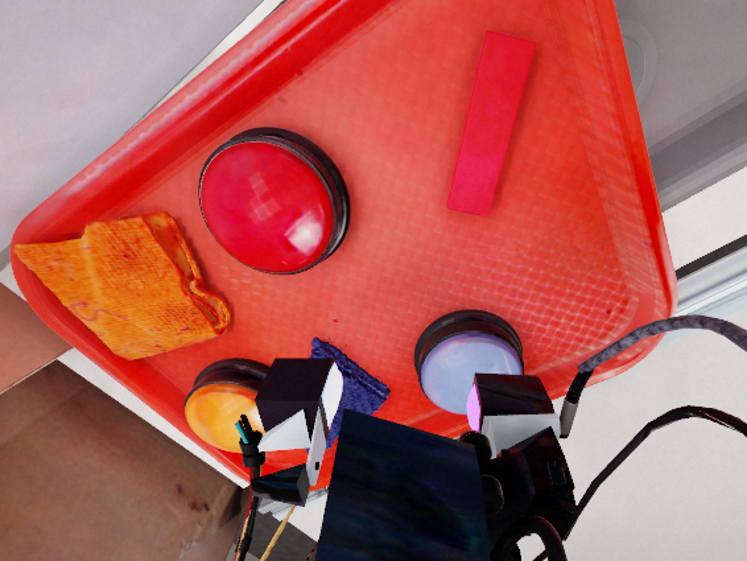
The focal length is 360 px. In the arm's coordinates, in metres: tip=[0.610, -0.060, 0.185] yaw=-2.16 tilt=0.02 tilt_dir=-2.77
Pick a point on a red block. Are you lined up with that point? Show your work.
Red block: at (502, 106)
Spot straight below the gripper: (409, 290)
Offset right in the image ~ 0.049 m
Offset up in the image ~ 0.109 m
Image right, in the arm's axes = (cos(yaw), sin(yaw)) = (cos(-2.16), sin(-2.16)) = (-0.556, -0.831)
Image up, in the arm's axes = (-sin(yaw), cos(yaw)) = (0.831, -0.556)
Move = offset right * image right + offset up * image up = 0.049 * (-0.556, -0.831) + 0.109 * (0.831, -0.556) = (0.063, -0.101) m
Target = tip + move = (0.610, -0.060) + (0.063, -0.101) = (0.673, -0.161) m
Distance to move = sqrt(0.063**2 + (-0.101)**2) = 0.119 m
Lined up (within 0.02 m)? 0.119 >= 0.02, so no
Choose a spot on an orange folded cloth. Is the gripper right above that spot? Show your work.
Orange folded cloth: at (114, 277)
Spot straight below the gripper: (409, 290)
Offset right in the image ~ -0.182 m
Offset up in the image ~ 0.017 m
Image right, in the arm's axes = (cos(yaw), sin(yaw)) = (cos(-2.16), sin(-2.16)) = (-0.556, -0.831)
Image up, in the arm's axes = (-sin(yaw), cos(yaw)) = (0.831, -0.556)
Move = offset right * image right + offset up * image up = -0.182 * (-0.556, -0.831) + 0.017 * (0.831, -0.556) = (0.115, 0.142) m
Target = tip + move = (0.610, -0.060) + (0.115, 0.142) = (0.725, 0.082) m
Distance to move = sqrt(0.115**2 + 0.142**2) = 0.183 m
Lined up (within 0.02 m)? 0.183 >= 0.02, so no
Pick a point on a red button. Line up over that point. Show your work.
Red button: at (288, 201)
Spot straight below the gripper: (409, 290)
Offset right in the image ~ -0.060 m
Offset up in the image ~ 0.067 m
Image right, in the arm's axes = (cos(yaw), sin(yaw)) = (cos(-2.16), sin(-2.16)) = (-0.556, -0.831)
Image up, in the arm's axes = (-sin(yaw), cos(yaw)) = (0.831, -0.556)
Move = offset right * image right + offset up * image up = -0.060 * (-0.556, -0.831) + 0.067 * (0.831, -0.556) = (0.089, 0.013) m
Target = tip + move = (0.610, -0.060) + (0.089, 0.013) = (0.699, -0.047) m
Distance to move = sqrt(0.089**2 + 0.013**2) = 0.090 m
Lined up already (within 0.02 m)? 0.090 >= 0.02, so no
